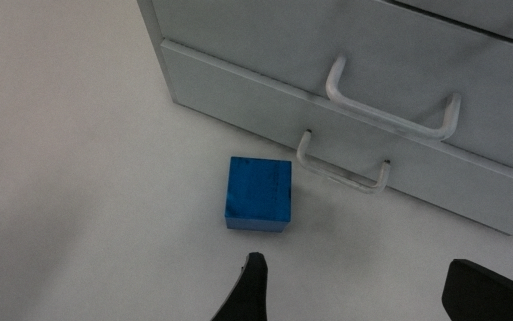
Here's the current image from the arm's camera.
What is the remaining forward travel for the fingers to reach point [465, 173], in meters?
Around 0.088 meters to go.
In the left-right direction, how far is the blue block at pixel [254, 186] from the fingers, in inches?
From here, 1.5 inches left.
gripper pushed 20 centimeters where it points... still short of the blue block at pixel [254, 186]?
Nope.
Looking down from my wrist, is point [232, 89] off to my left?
Yep.
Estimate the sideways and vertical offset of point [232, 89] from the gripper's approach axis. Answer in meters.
It's 0.053 meters left and 0.067 meters up.
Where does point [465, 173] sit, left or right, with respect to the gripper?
I'm going with right.
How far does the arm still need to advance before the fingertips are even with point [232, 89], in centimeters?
Still 13.0 centimeters.
